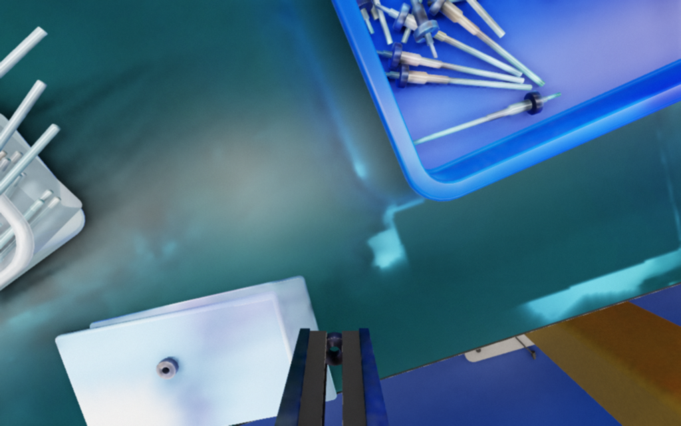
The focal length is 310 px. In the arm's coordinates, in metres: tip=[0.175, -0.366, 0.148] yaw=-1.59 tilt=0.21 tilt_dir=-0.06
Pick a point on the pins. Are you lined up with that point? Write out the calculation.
Pins: pixel (14, 173)
Spot straight below the gripper: (335, 280)
Offset right in the picture: about -0.154 m
Offset up in the picture: about 0.080 m
Picture right, in the arm's axes = (cos(yaw), sin(yaw)) = (cos(-1.59), sin(-1.59)) = (-0.019, -1.000)
Picture up, in the arm's axes = (-sin(yaw), cos(yaw)) = (1.000, -0.019)
Move = offset right * picture right + offset up * picture up = -0.154 * (-0.019, -1.000) + 0.080 * (1.000, -0.019) = (0.083, 0.152) m
New position = tip + move = (0.175, -0.366) + (0.083, 0.152) = (0.258, -0.214) m
Length of the move = sqrt(0.083^2 + 0.152^2) = 0.173 m
Lined up (within 0.02 m)? 0.173 >= 0.02, so no
